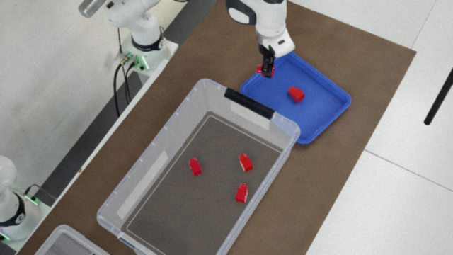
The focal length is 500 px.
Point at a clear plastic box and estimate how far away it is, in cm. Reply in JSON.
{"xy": [181, 214], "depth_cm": 164.6}
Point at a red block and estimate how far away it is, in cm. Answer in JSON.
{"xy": [197, 168], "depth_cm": 168.6}
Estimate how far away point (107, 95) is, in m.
2.756
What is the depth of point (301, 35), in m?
1.967
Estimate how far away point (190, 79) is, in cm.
190.3
